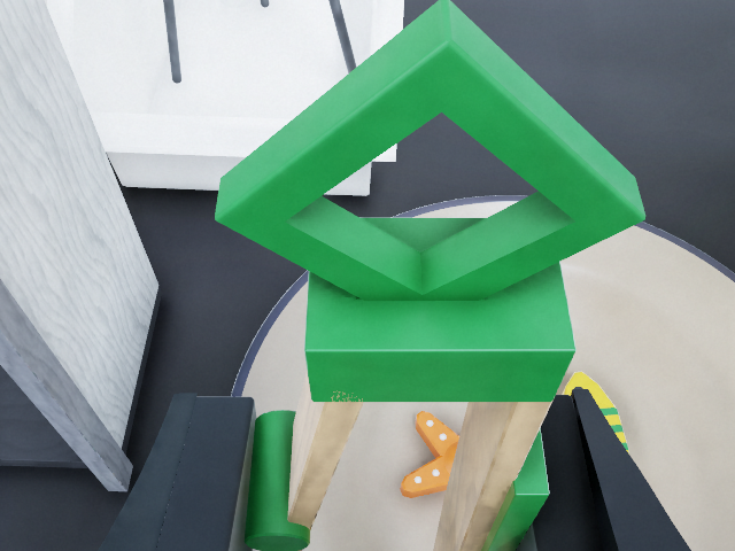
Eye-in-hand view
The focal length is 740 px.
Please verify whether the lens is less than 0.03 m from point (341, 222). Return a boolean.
False
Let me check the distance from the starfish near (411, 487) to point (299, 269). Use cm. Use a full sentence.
Between the starfish near (411, 487) and point (299, 269), the distance is 13.3 cm.
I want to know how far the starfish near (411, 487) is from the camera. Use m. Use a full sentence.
Seen from the camera, the starfish near (411, 487) lies at a depth of 0.264 m.
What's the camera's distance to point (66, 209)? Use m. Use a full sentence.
Seen from the camera, point (66, 209) lies at a depth of 0.240 m.
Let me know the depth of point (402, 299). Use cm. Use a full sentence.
In this image, the depth of point (402, 299) is roughly 7.1 cm.
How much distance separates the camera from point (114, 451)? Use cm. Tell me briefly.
Measured from the camera, point (114, 451) is 28.0 cm away.
